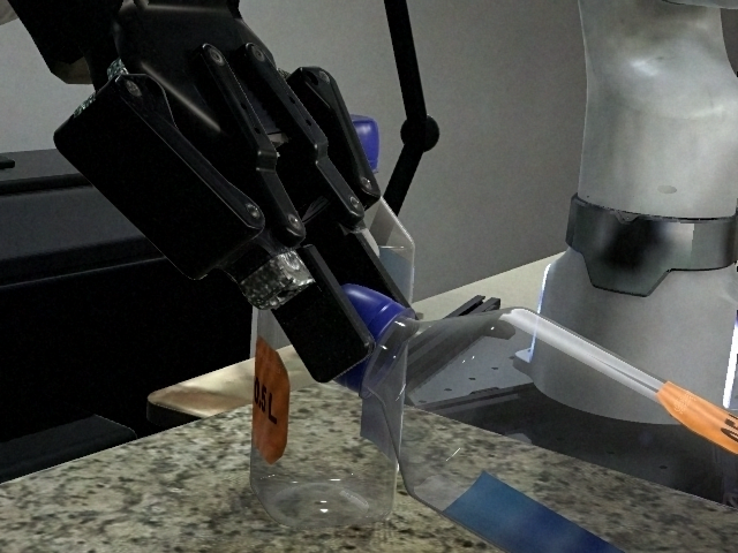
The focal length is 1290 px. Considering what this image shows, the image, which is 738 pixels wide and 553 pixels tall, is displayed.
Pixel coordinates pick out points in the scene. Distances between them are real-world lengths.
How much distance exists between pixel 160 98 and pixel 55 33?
51 mm

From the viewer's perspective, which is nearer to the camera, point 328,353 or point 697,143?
point 328,353

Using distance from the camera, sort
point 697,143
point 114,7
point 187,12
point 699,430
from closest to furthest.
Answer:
point 699,430 < point 114,7 < point 187,12 < point 697,143

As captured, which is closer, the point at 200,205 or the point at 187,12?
the point at 200,205

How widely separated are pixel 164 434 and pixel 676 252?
376 mm

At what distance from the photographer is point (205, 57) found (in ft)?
1.28

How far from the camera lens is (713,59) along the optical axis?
891mm

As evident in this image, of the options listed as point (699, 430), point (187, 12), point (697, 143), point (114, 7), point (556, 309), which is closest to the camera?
point (699, 430)

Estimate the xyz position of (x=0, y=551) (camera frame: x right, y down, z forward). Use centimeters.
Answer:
(-15.2, 11.4, 53.4)

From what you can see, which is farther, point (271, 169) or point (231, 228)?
point (271, 169)

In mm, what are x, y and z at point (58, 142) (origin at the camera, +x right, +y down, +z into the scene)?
(-86, -37, 357)

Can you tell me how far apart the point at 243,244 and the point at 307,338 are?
0.122 ft

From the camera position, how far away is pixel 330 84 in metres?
0.46

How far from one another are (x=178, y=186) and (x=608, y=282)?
1.862 feet

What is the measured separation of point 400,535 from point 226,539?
78mm

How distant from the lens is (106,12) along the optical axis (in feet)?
1.25

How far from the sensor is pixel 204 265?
0.37 metres

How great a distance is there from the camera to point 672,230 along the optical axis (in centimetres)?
86.0

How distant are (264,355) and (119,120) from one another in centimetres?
24.1

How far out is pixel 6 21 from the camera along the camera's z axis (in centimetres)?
48.8

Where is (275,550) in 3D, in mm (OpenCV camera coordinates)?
(-40, 117, 554)

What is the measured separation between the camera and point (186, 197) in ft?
1.18

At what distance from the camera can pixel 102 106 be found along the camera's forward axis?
0.35 metres
